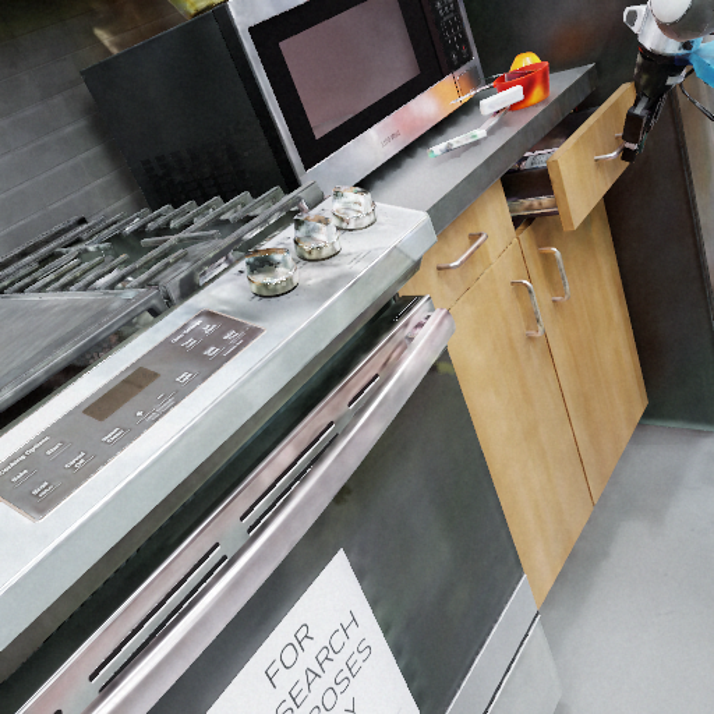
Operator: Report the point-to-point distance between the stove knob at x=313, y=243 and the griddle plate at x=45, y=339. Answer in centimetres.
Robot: About 27.7 cm.
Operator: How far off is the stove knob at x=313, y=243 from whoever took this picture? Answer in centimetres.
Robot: About 73.3 cm.
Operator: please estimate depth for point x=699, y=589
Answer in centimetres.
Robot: About 131.4 cm.
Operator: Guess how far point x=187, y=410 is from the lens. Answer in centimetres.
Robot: About 58.0 cm.
